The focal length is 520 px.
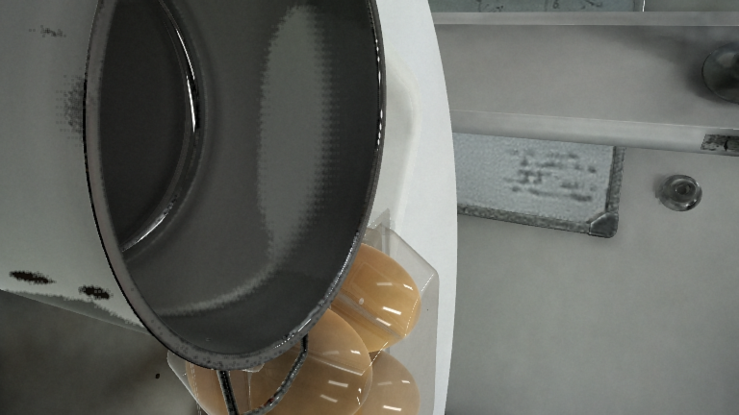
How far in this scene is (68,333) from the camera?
0.454ft

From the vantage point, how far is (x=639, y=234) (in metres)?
0.84

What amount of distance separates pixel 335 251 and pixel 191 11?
82 mm

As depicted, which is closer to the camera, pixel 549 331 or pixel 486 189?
pixel 549 331

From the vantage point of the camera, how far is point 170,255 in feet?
0.49

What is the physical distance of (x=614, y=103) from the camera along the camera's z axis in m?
0.59

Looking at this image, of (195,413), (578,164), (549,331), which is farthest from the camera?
(578,164)

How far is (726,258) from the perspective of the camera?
79.2 centimetres

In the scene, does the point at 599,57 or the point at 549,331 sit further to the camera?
the point at 549,331

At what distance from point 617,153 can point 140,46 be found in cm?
88.1

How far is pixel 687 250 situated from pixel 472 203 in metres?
0.34

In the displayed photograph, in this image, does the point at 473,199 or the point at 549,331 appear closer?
the point at 549,331

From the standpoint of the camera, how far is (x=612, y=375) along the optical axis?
2.606 ft

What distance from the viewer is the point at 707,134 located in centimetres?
56.0

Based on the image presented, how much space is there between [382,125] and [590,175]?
832mm

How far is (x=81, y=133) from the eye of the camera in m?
0.07

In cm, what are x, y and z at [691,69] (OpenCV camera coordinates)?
(36.3, -15.6, 58.7)

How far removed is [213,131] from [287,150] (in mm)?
29

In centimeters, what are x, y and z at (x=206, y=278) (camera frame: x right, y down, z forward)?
(-4.3, 1.9, 13.9)

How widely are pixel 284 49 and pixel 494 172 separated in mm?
828

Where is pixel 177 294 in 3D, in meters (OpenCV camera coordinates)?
(-0.048, 0.022, 0.132)

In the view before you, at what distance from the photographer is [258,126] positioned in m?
0.16

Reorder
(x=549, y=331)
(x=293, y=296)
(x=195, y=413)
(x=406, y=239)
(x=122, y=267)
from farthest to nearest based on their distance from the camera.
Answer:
(x=549, y=331)
(x=406, y=239)
(x=195, y=413)
(x=293, y=296)
(x=122, y=267)
